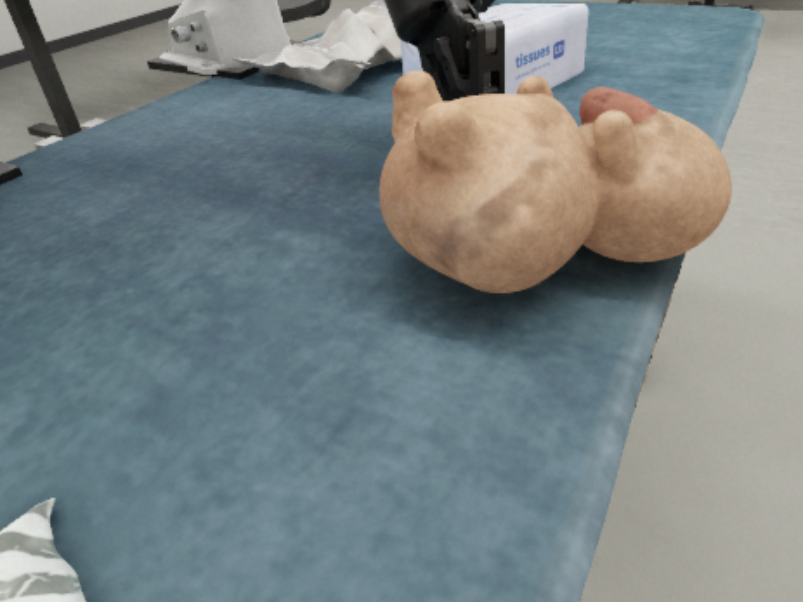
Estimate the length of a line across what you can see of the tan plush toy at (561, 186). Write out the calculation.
Actual size ≈ 22.3 cm
Endpoints: (380, 178), (731, 194)
Size in pixels = √((731 − 380)² + (194 − 178)²) = 351 px
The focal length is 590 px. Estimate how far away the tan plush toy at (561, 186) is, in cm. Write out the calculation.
Distance = focal length × actual size ÷ size in pixels = 590 × 22.3 ÷ 351 = 37.5 cm
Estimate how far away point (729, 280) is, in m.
1.572
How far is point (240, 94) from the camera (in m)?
0.810
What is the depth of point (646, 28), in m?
0.953
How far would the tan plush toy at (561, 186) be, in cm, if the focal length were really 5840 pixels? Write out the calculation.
Distance = focal length × actual size ÷ size in pixels = 5840 × 22.3 ÷ 351 = 371.0 cm
